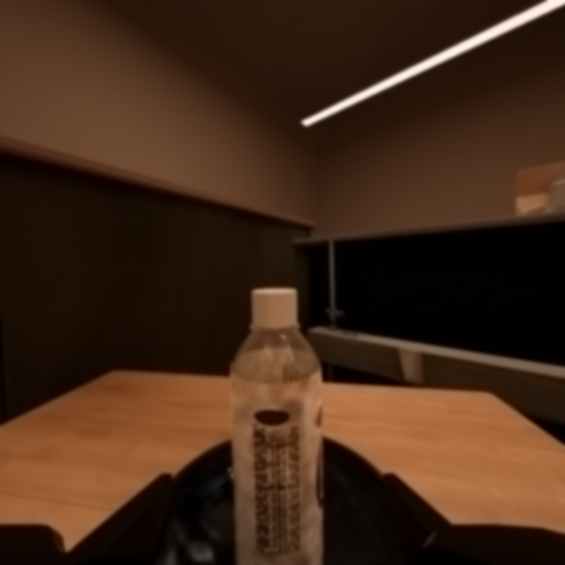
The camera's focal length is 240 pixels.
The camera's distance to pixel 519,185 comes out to 72.1 cm.
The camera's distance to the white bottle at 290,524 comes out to 14.7 cm.
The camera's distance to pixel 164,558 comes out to 17.3 cm.
